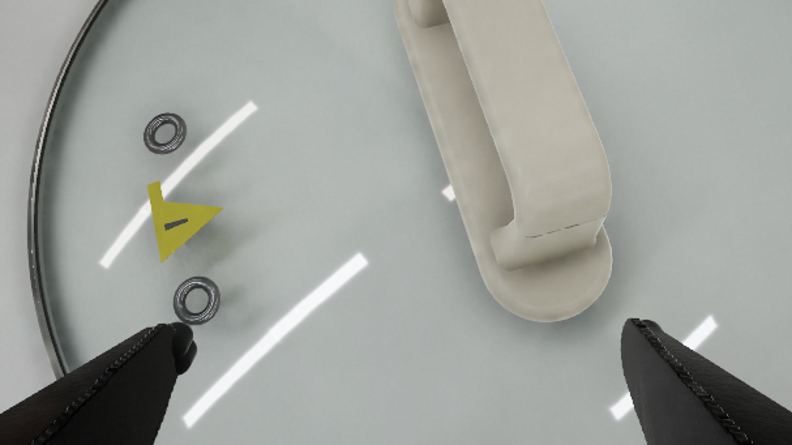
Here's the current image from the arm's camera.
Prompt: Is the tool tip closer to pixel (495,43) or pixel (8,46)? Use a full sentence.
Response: Of pixel (495,43) and pixel (8,46), the fingers are closer to pixel (495,43).

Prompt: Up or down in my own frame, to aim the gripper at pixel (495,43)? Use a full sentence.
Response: For pointing at pixel (495,43), the required vertical shift in the gripper's frame is up.

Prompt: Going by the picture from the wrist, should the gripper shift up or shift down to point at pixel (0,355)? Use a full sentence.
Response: In my own camera frame, to point at pixel (0,355) I have to go down.

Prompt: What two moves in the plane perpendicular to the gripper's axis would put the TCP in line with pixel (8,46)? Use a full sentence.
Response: The alignment correction needed for pixel (8,46) in gripper coordinates is 13.8 centimetres left and 1.6 centimetres up.

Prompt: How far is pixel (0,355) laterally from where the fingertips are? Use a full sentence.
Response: In the left-right direction, pixel (0,355) is displaced from the claw by 12.1 centimetres left.

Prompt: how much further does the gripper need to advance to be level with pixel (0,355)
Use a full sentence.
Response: The along-axis distance from the fingertips to pixel (0,355) works out to 9.2 centimetres.

